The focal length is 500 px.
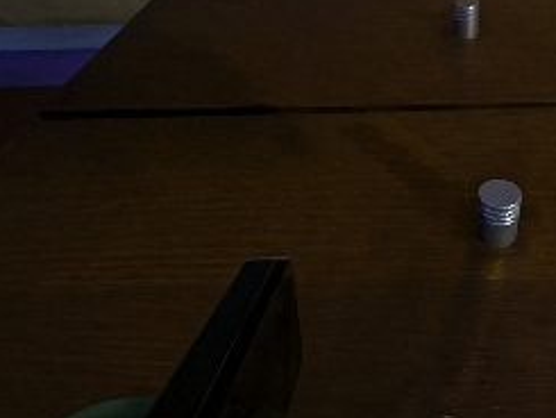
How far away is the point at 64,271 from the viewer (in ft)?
0.540

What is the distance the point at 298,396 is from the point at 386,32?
17.6cm

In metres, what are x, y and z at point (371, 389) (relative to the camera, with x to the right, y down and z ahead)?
(0.023, 0.040, 0.114)

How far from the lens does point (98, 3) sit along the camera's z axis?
4.260 feet

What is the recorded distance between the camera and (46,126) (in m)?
0.224

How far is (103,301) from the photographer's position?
0.502ft

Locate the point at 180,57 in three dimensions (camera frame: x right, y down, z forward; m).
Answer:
(-0.039, -0.070, 0.247)

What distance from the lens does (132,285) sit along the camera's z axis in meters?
0.155

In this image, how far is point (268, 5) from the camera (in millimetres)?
276

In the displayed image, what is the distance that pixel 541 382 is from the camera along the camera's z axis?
103 mm

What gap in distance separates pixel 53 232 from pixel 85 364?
52 mm

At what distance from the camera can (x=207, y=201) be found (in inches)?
6.79

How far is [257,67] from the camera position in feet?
0.749

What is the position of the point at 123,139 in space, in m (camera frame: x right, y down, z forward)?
(-0.051, -0.027, 0.207)
